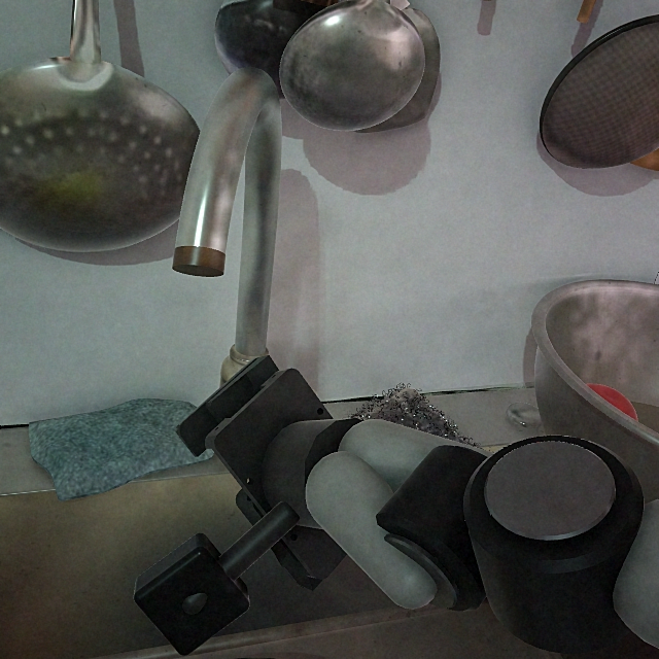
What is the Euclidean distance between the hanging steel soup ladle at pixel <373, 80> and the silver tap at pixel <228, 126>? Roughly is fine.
about 14 centimeters
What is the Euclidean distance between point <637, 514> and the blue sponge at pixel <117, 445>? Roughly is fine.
about 42 centimeters
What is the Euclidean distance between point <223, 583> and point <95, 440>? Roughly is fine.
about 26 centimeters
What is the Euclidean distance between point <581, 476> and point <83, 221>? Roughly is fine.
about 35 centimeters
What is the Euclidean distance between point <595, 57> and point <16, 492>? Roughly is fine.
about 52 centimeters
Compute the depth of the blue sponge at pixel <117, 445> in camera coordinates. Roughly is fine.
about 59 centimeters
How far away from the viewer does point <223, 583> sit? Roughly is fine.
about 37 centimeters
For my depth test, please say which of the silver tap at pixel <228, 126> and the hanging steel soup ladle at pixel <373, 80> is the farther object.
the hanging steel soup ladle
